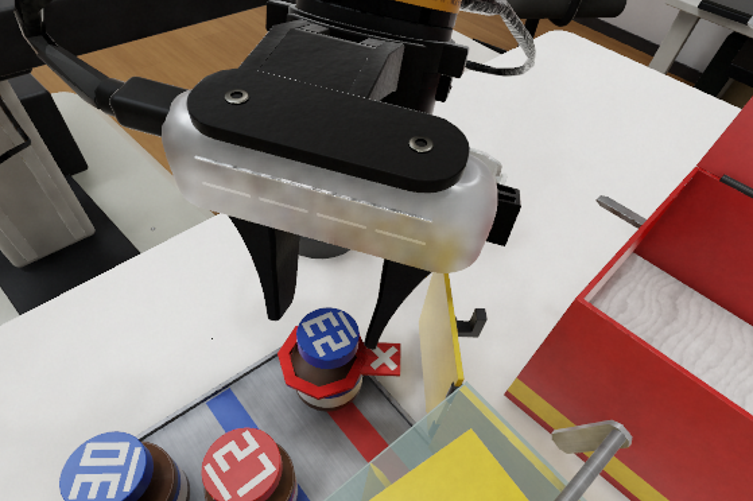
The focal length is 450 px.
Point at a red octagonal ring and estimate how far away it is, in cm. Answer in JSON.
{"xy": [377, 360], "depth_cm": 25.4}
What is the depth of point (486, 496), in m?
0.17
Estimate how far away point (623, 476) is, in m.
0.26
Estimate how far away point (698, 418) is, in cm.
19.9
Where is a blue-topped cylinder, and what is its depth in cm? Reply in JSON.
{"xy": [334, 346], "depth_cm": 23.3}
